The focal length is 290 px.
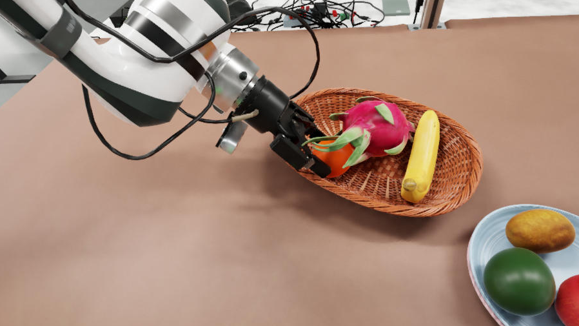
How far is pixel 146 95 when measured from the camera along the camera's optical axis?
11.97 inches

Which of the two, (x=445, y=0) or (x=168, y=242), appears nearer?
(x=168, y=242)

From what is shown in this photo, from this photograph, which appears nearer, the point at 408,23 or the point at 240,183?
the point at 240,183

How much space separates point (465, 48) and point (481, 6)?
0.901ft

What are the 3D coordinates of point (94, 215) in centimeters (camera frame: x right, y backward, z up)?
(-36.5, -54.4, -9.9)

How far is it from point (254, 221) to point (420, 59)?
0.59m

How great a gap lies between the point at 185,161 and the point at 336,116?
0.33m

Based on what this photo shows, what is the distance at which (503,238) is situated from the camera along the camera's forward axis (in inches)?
16.50

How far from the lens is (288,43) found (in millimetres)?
871

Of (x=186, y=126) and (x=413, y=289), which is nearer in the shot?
(x=186, y=126)

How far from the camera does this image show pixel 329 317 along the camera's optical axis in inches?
15.52

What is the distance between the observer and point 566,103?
1.936 ft

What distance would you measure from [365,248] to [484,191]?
8.95 inches

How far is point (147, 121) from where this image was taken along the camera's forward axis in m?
0.33

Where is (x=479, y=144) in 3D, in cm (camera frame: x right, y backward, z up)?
(35.5, -54.9, 3.4)

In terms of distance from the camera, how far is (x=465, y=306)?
0.39m

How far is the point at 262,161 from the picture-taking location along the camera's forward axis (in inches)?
22.95

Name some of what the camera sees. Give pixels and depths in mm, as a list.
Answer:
- green avocado [529,281]: 323 mm
- yellow-brown oval fruit [546,230]: 364 mm
- yellow banana [423,148]: 484 mm
- pink dragon fruit [389,135]: 473 mm
